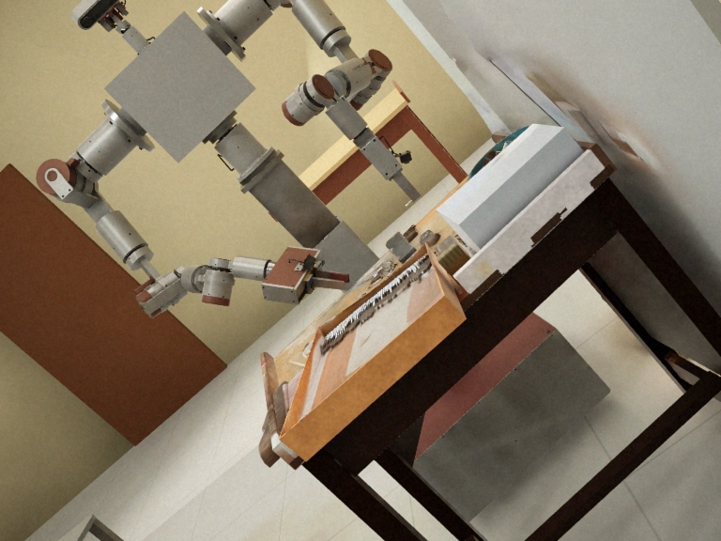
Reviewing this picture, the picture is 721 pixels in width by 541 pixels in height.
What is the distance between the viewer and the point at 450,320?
3.874ft

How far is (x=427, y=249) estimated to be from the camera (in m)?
1.395

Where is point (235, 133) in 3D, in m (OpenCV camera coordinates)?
(-0.335, -0.365, 2.005)

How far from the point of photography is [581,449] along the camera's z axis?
81.41 inches

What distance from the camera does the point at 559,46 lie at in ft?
3.936

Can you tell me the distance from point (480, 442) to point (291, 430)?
973 mm

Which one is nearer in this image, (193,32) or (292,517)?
(193,32)

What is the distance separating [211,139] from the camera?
79.40 inches

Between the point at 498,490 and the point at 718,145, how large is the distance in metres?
1.328

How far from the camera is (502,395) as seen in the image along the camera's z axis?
6.634 feet

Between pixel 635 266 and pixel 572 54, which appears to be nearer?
pixel 572 54

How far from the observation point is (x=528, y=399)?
203.6 cm

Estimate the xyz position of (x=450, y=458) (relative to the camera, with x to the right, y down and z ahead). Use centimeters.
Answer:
(24.4, 51.1, 203.7)

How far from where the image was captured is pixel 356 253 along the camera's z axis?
6.889 feet

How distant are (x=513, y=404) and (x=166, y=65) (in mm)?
1273

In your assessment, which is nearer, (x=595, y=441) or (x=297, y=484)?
(x=595, y=441)

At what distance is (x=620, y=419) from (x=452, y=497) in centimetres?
50.4
